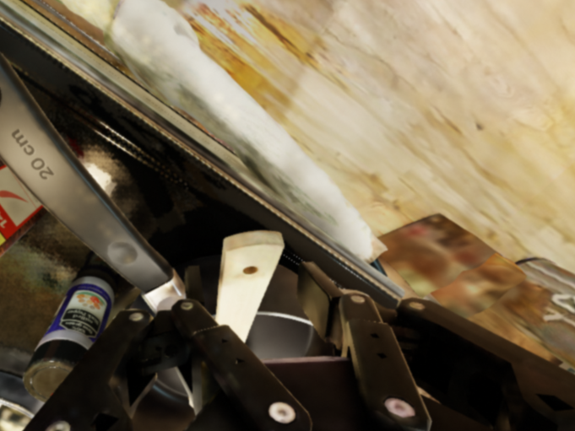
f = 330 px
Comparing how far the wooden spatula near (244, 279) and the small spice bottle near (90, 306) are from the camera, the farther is the small spice bottle.
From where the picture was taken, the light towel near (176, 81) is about 0.31 metres away.
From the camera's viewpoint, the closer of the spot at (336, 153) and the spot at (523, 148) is the spot at (336, 153).
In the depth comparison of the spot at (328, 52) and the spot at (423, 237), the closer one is the spot at (328, 52).
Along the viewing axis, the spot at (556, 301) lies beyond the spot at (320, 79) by 0.34 metres.
